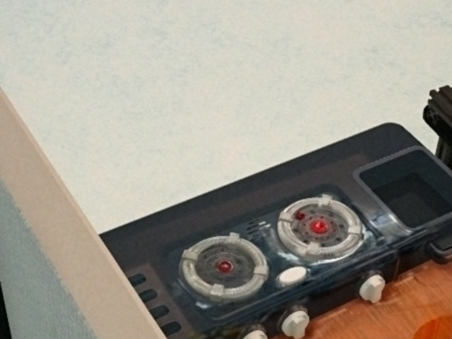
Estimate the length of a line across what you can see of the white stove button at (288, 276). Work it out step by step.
True size: about 3.0 cm
Edge pixels: (279, 280), (306, 271)
Size in pixels = sqrt((306 - 279)^2 + (280 - 271)^2) = 28 px
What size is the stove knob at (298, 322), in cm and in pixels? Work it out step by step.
True size: about 2.9 cm
Edge pixels: (286, 335), (307, 314)
Size in pixels = sqrt((307 - 286)^2 + (335 - 314)^2) = 30 px
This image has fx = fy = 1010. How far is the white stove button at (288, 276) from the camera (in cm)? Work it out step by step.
Distance from the camera = focal length * true size / size in pixels = 1010 * 3.0 / 28 = 108.2 cm
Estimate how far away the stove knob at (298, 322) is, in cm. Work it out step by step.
Distance from the camera = focal length * true size / size in pixels = 1010 * 2.9 / 30 = 97.6 cm
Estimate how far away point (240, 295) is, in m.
0.965
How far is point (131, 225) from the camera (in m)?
1.029
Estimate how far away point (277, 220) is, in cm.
105.0
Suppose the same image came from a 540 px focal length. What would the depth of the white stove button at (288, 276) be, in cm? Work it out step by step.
Distance from the camera = focal length * true size / size in pixels = 540 * 3.0 / 28 = 57.9 cm
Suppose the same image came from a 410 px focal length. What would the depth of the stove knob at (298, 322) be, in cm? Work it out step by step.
Distance from the camera = focal length * true size / size in pixels = 410 * 2.9 / 30 = 39.6 cm
